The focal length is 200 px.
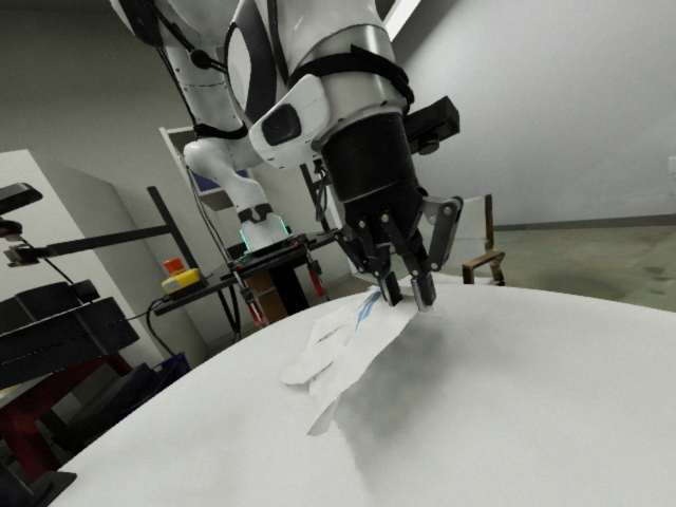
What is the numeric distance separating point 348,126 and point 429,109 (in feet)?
0.316

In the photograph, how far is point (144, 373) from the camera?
4.115ft

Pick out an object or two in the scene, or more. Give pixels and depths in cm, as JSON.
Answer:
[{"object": "towel", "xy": [342, 365], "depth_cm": 17.7}, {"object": "yellow emergency stop box", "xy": [191, 280], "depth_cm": 52.3}]

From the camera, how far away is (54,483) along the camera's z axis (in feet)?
0.881

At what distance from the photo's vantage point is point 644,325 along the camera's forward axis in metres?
0.210

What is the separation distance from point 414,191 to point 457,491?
0.750 ft

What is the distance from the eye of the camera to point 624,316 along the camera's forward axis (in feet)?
0.744

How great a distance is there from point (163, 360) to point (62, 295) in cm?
169.1

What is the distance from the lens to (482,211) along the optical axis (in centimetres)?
86.2

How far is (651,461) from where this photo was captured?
0.429 ft

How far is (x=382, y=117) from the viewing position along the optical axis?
0.468ft

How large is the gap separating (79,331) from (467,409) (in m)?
0.381

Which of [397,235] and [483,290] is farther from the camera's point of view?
[483,290]

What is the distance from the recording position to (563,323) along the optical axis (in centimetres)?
24.4

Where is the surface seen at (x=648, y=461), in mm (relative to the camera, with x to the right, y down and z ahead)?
(208, 139, 131)

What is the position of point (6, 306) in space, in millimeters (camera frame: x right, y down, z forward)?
(-269, 43, 159)

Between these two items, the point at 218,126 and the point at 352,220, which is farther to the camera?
the point at 218,126

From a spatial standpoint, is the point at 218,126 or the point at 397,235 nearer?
the point at 397,235
